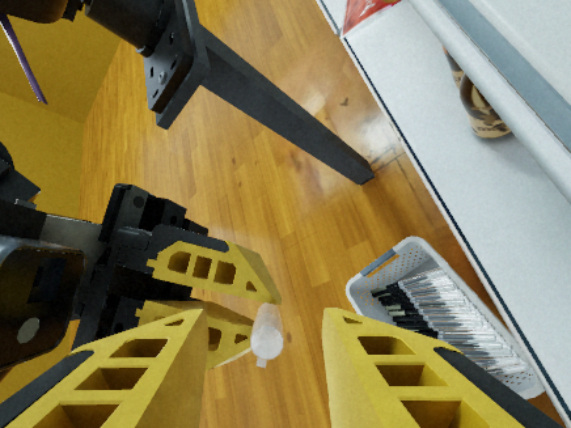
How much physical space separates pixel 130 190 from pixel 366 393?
149 mm

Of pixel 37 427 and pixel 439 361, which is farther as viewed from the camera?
pixel 439 361

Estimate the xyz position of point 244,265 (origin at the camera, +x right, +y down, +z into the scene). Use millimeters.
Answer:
(-22, 27, 130)

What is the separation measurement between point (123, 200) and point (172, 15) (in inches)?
8.88

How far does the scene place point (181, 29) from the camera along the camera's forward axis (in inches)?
10.27

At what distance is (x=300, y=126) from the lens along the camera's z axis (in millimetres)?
463

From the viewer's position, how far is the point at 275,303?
0.422 ft

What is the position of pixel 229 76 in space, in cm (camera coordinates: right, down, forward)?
(-7.4, -16.4, 35.5)

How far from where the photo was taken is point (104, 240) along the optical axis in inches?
5.39

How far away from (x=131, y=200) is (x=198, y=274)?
0.057m

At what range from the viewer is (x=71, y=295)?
0.102 m

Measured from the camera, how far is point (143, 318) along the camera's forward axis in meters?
0.120

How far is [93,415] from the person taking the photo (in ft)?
0.137

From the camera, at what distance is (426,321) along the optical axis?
0.502 metres

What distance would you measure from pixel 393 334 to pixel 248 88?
1.216 ft

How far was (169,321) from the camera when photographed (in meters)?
0.074

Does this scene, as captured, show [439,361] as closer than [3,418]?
No

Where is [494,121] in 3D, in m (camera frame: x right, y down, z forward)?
(0.250, -0.107, 0.374)

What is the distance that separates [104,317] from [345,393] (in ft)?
0.400
